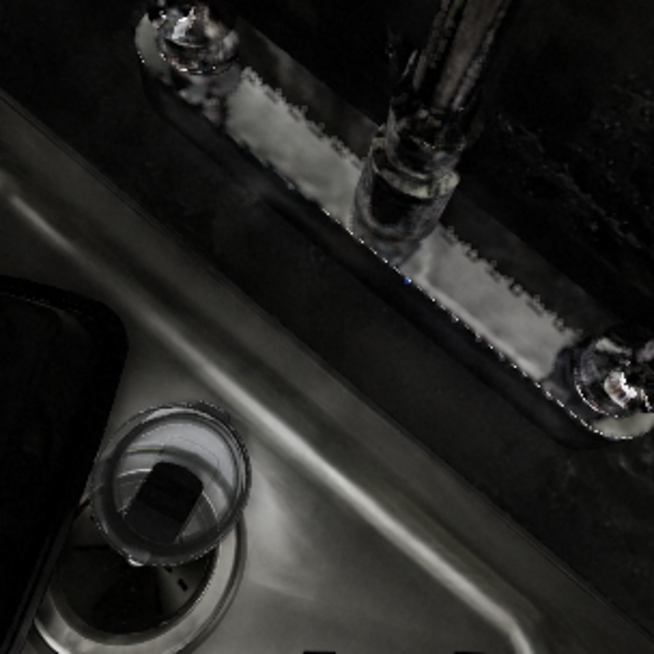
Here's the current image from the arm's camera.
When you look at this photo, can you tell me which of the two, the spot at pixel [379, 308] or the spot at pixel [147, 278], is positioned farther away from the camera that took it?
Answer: the spot at pixel [147, 278]
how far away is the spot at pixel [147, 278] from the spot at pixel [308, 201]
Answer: 18.3 cm
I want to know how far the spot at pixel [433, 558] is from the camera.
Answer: 29.4 cm
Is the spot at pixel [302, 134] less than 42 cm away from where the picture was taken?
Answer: yes
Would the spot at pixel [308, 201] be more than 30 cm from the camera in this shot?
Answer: no
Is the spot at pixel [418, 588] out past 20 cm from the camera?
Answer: yes
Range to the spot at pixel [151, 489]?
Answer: 29.1 cm
